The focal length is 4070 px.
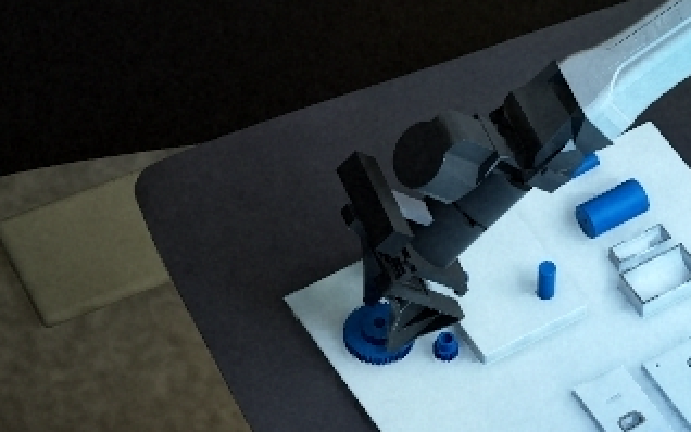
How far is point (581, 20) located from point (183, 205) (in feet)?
1.376

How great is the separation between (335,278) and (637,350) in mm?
273

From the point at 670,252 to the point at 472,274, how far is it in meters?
0.175

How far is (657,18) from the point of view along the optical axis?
3.335m

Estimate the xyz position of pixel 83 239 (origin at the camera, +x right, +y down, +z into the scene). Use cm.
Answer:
(-29.8, 2.7, 464.1)

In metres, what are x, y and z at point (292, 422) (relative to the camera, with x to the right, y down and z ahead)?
(-0.045, 0.176, 3.478)

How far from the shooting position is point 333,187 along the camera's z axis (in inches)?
143.00

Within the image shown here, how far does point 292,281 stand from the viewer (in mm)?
3570

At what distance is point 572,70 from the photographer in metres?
3.355

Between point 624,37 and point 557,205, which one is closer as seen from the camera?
point 624,37

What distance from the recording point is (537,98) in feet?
11.043

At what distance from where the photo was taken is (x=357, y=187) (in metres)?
3.372

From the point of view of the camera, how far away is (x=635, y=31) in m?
3.343

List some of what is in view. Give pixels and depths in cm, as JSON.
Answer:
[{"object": "large blue cylinder", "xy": [602, 205], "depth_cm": 356.9}]

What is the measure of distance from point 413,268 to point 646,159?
0.340m

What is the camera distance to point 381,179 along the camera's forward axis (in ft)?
11.097

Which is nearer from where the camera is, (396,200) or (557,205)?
(396,200)
